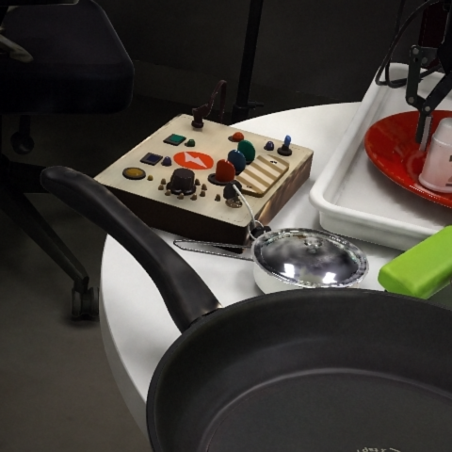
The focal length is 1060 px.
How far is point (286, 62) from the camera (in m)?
3.023
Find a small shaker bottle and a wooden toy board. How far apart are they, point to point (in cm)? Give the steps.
Small shaker bottle: pixel (451, 157), depth ≈ 108.3 cm
Wooden toy board: pixel (173, 174), depth ≈ 95.7 cm
Difference in the image plane ≈ 26.9 cm
Depth difference = 108.3 - 95.7 = 12.6 cm
Distance = sqrt(difference in the image plane^2 + depth difference^2) = sqrt(26.9^2 + 12.6^2) = 29.7 cm
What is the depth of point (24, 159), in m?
2.633
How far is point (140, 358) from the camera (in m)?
0.784
